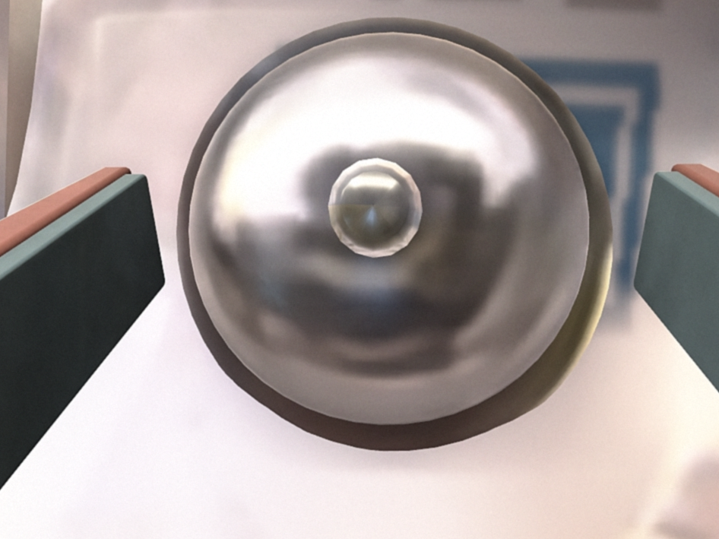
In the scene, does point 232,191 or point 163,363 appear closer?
point 232,191

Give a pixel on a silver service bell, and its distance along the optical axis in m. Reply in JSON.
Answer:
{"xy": [413, 274], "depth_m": 0.085}

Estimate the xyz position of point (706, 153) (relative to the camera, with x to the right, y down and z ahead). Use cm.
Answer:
(7.0, -2.4, 12.1)

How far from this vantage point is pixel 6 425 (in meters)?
0.060

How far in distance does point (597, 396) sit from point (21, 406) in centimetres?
9.9

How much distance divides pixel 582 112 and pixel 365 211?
6.9cm

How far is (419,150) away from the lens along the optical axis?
0.274 ft

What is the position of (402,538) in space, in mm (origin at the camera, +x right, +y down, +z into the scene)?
(8, 53, 117)

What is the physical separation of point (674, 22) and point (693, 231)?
67mm

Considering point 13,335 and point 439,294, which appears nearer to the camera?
point 13,335

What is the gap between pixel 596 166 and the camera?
4.42 inches

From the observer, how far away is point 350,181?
73mm

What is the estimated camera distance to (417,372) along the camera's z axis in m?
0.092

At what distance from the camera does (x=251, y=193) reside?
0.291 feet

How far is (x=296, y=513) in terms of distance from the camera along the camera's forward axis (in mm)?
118

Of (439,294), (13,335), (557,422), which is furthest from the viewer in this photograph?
(557,422)

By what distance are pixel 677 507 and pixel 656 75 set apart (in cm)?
8.6

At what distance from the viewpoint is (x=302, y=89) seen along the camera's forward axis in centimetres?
8.9
